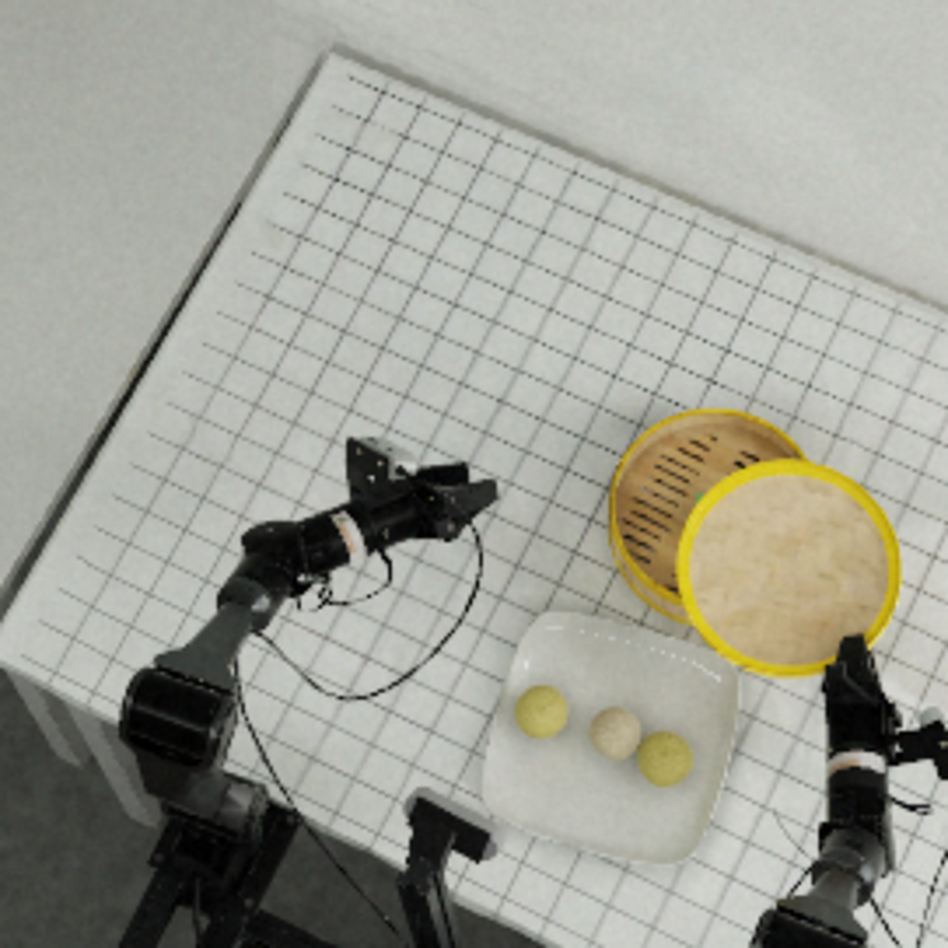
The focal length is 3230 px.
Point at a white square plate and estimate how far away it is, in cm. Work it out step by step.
Position in the image: (676, 680)
Edges: (497, 706), (727, 772)
Size in the image = √((727 − 497)² + (772 − 706)²) = 239 px
Physical size ≈ 24.0 cm
Distance = focal length × physical size / size in the image = 3230 × 24.0 / 239 = 324.4 cm
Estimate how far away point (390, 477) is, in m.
3.098
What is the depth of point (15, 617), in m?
3.418
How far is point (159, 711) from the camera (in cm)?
290.4
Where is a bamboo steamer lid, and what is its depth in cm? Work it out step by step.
Position in the image: (788, 557)
Edges: (675, 568), (902, 568)
Size in the image = 902 − 675 = 227 px
Physical size ≈ 22.1 cm
Distance = focal length × physical size / size in the image = 3230 × 22.1 / 227 = 314.5 cm
